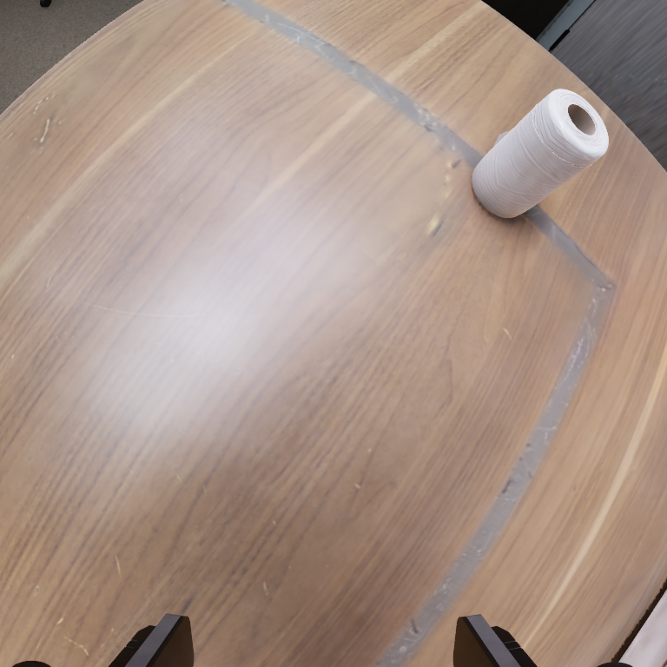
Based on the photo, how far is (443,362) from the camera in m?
0.265

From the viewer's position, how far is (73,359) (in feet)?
0.718

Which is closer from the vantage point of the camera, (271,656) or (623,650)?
(271,656)

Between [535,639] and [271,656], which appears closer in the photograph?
[271,656]

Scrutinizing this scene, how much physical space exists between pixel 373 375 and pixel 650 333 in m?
0.267

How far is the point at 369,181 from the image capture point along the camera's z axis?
0.904ft

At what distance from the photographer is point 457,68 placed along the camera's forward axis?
31.5cm

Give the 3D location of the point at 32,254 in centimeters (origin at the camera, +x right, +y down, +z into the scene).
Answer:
(-18.9, -5.1, 22.2)

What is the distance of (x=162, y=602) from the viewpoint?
20.6cm

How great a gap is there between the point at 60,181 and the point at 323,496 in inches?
10.31

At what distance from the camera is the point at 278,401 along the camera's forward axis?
24.0 centimetres

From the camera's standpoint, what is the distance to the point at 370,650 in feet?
0.737

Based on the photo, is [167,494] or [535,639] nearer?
[167,494]

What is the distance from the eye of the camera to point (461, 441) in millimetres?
259

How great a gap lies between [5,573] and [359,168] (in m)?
0.356

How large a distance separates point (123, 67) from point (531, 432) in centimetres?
39.8

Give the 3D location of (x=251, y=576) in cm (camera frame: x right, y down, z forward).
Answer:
(-4.7, 14.1, 22.0)

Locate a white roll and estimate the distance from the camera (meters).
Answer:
(548, 143), 0.208 meters
